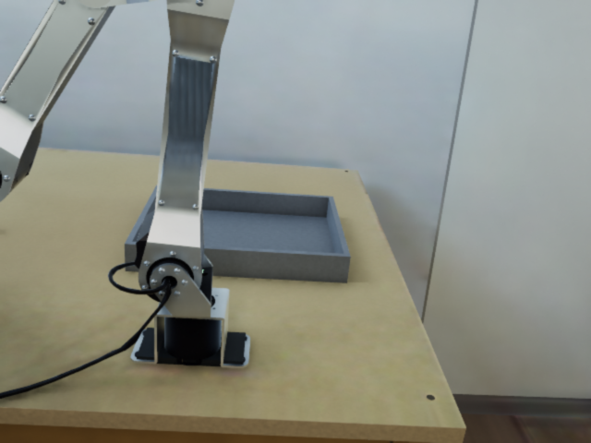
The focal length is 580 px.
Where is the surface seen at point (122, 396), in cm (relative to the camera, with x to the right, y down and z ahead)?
(-15.7, 15.9, 52.8)

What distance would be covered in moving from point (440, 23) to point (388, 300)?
2.231 feet

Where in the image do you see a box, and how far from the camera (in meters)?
[312,253], 0.749 meters

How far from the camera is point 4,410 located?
505 millimetres

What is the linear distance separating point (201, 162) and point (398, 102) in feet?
2.63

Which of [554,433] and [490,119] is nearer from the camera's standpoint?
[490,119]

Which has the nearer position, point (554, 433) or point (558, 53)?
point (558, 53)

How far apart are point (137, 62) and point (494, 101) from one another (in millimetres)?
743

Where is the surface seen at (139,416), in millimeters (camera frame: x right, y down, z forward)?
(-137, 172, 512)

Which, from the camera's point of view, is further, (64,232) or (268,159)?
(268,159)

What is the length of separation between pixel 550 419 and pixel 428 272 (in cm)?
58.0

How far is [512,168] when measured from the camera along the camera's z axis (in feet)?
4.23

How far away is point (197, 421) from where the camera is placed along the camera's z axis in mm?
516

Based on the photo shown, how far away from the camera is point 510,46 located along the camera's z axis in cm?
118.7

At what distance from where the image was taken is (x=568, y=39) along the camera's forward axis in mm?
1187

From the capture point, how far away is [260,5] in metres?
1.14

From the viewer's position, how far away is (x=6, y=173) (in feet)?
1.58

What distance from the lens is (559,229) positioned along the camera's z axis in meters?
1.35
